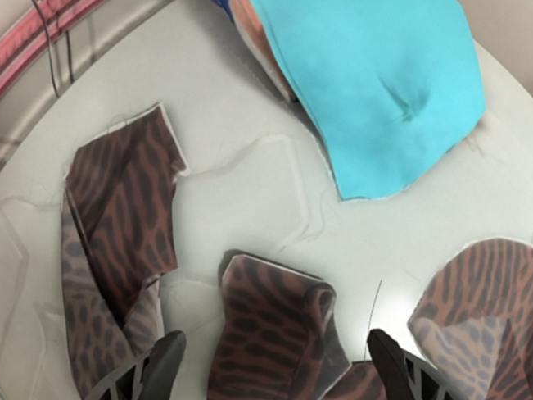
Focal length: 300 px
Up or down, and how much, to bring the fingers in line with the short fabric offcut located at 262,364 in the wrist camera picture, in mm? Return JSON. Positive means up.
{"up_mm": -41}

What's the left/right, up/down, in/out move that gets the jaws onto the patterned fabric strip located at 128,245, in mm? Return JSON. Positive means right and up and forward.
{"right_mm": -91, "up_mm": 17, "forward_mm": 54}

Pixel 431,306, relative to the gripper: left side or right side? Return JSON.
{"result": "right"}

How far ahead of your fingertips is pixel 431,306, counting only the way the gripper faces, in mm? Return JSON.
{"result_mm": 40}

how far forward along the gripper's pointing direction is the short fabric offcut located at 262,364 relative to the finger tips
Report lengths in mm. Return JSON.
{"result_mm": 22}

